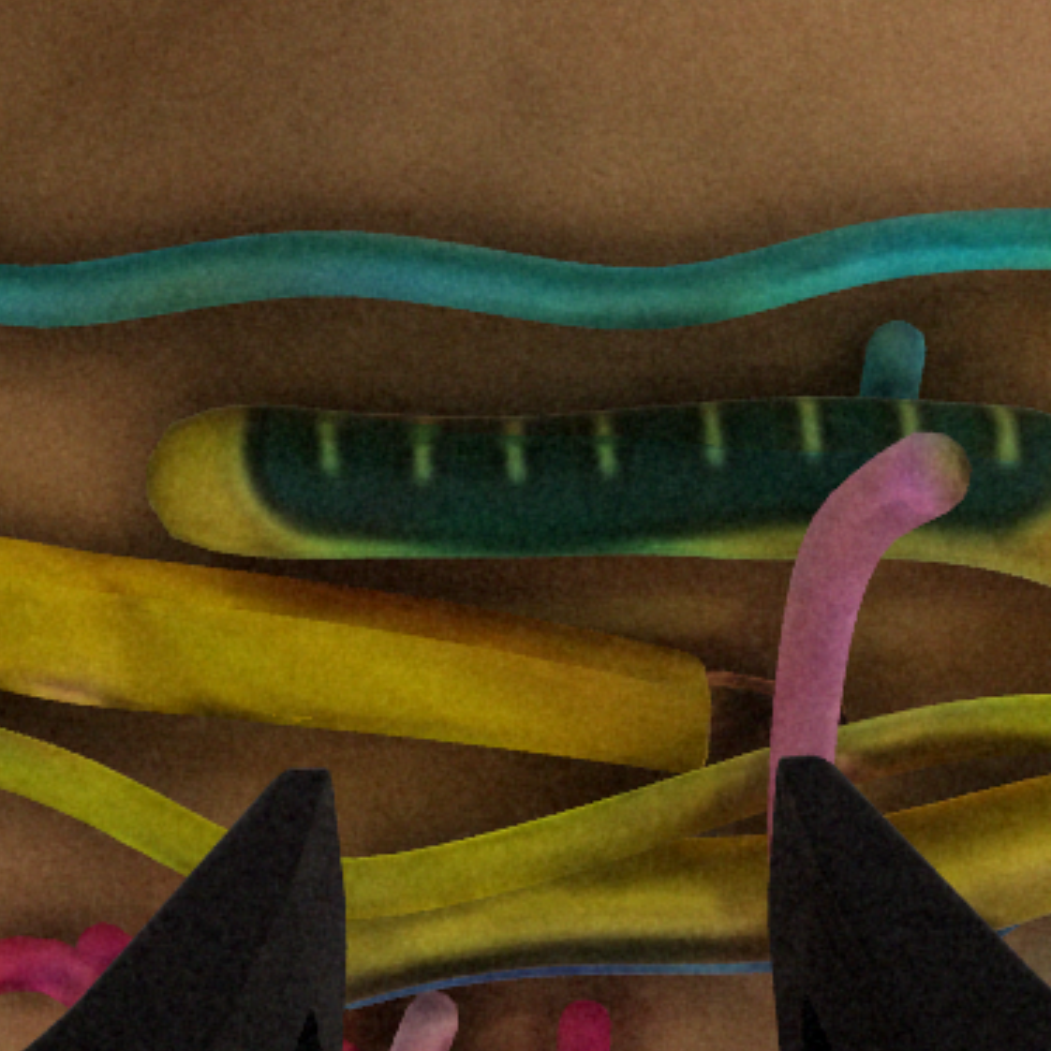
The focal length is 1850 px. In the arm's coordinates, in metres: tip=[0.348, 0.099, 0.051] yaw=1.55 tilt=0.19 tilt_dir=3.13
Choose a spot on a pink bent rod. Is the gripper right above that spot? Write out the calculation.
Pink bent rod: pixel (802, 687)
Spot straight below the gripper: (547, 378)
Error right in the picture ≈ 0.023 m
Error up in the picture ≈ -0.021 m
Picture right, in the arm's axes = (cos(yaw), sin(yaw)) = (cos(1.55), sin(1.55)) = (0.021, 1.000)
Picture up, in the arm's axes = (-sin(yaw), cos(yaw)) = (-1.000, 0.021)
Move = error right * picture right + error up * picture up = 0.023 * (0.021, 1.000) + (-0.021) * (-1.000, 0.021) = (0.021, 0.023) m
Target = tip + move = (0.348, 0.099) + (0.021, 0.023) = (0.369, 0.122) m
Distance to move = sqrt(0.021^2 + 0.023^2) = 0.031 m
Lined up (within 0.02 m)? 0.031 >= 0.02, so no
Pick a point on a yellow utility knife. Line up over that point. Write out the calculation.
Yellow utility knife: pixel (43, 611)
Spot straight below the gripper: (547, 378)
Error right in the picture ≈ -0.056 m
Error up in the picture ≈ -0.022 m
Picture right, in the arm's axes = (cos(yaw), sin(yaw)) = (cos(1.55), sin(1.55)) = (0.021, 1.000)
Picture up, in the arm's axes = (-sin(yaw), cos(yaw)) = (-1.000, 0.021)
Move = error right * picture right + error up * picture up = -0.056 * (0.021, 1.000) + (-0.022) * (-1.000, 0.021) = (0.021, -0.056) m
Target = tip + move = (0.348, 0.099) + (0.021, -0.056) = (0.369, 0.043) m
Distance to move = sqrt(0.021^2 + (-0.056)^2) = 0.060 m
Lined up to begin with (within 0.02 m)? 0.060 >= 0.02, so no
